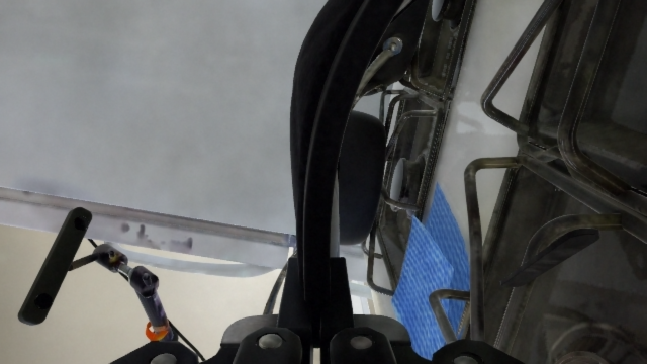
the burner grate at <599, 177> distance from viewpoint: 0.184 meters.
the light grey panel at <243, 244> observed depth: 0.845 meters.
the burner grate at <599, 177> / the light grey panel at <243, 244> distance: 0.714 meters.
